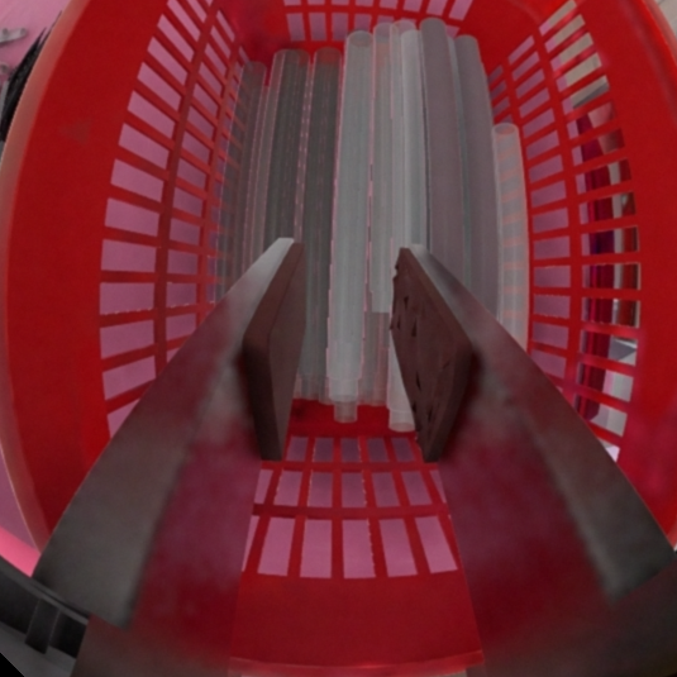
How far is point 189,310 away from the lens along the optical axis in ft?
0.300

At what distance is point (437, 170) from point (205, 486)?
0.299ft

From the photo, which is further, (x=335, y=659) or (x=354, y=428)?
(x=354, y=428)

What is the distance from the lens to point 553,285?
0.128 metres

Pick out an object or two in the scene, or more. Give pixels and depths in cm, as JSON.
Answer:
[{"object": "loose pen barrel", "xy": [433, 51], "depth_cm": 7.7}]

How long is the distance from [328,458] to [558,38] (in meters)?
0.640

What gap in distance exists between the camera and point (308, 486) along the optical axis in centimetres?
9.4

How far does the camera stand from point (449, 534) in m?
0.074

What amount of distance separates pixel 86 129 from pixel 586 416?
0.228m

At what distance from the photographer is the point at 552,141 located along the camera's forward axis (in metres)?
0.120

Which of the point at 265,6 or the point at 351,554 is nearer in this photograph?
the point at 265,6

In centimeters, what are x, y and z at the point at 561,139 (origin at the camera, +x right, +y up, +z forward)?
(6.7, 5.9, 7.3)

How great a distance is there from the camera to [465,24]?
0.087m

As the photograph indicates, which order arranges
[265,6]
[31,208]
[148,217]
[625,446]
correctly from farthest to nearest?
[148,217] > [265,6] > [625,446] > [31,208]

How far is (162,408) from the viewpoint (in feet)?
0.080

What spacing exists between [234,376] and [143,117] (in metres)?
0.160

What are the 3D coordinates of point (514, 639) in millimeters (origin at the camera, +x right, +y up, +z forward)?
(15, -27, 18)

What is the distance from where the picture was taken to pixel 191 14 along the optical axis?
5.9 centimetres
